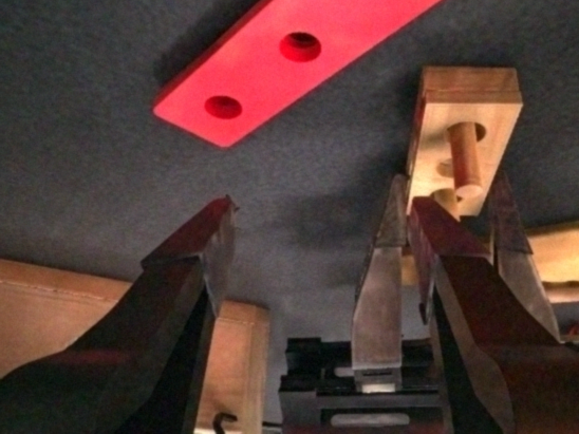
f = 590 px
To get my fingers lined up with the small block @ [437, 75], which way and how far do I move sideways? Use a full sentence.
For the fingers to line up with the small block @ [437, 75], the hand should shift 3.4 cm right.
The small block @ [437, 75] — how far ahead of the fingertips along the approach axis? Use a full sentence.
The forward distance from the fingertips along the gripper's pointing direction to the small block @ [437, 75] is 4.3 cm.
How far forward of the tool tip is point [231, 78], along the tool axis? Use a full sentence.
In the pointing direction, the distance still to close between the jaws and point [231, 78] is 3.5 cm.
I need the approach-axis distance from the fingertips to point [291, 83]. Use a full sentence.
In the gripper's forward direction, the gap from the tips to point [291, 83] measures 3.6 cm.
What is the fingertip distance to point [429, 88]? Use a full sentence.
The distance separating point [429, 88] from the fingertips is 5.3 cm.
